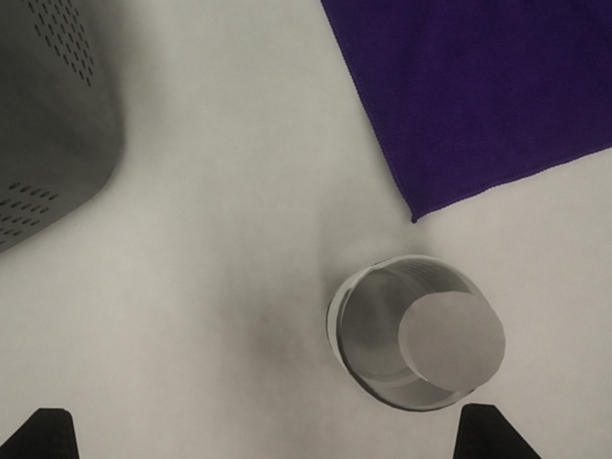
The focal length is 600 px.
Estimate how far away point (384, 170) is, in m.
0.351
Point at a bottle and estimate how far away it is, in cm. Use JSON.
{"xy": [448, 330], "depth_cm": 18.2}
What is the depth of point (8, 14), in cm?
20.6
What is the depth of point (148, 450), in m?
0.327
